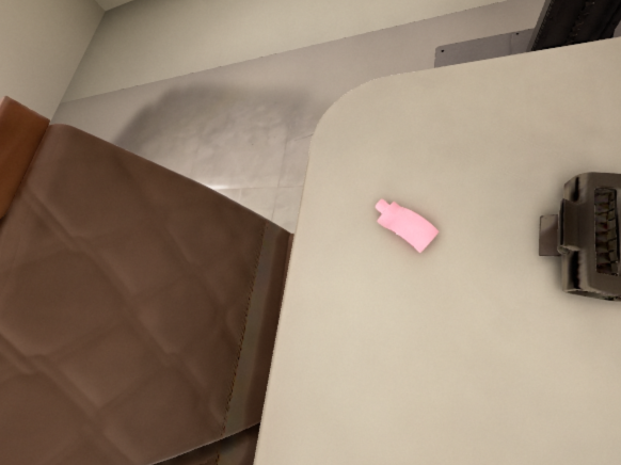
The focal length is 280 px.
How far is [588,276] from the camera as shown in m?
0.205

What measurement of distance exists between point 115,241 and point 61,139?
5.56 inches

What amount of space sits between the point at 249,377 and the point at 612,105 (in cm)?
66.1

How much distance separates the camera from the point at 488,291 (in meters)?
0.252

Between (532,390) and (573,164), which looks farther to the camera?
(573,164)

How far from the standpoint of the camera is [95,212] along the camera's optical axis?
365 mm

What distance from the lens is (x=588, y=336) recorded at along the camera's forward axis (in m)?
0.219

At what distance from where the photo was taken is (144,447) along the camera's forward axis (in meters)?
0.388

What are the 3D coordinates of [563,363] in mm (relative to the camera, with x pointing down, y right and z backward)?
(103, 201, -220)

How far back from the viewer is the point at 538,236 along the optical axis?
0.252 m

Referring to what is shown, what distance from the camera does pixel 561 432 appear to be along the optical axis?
0.684 ft

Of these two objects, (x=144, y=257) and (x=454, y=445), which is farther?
(x=144, y=257)

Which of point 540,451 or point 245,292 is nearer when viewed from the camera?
point 540,451

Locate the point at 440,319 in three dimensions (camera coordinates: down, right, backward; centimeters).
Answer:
(8.1, 12.1, -25.9)

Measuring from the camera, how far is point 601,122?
262mm

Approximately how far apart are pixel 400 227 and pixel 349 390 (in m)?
0.167

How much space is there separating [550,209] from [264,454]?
1.181ft
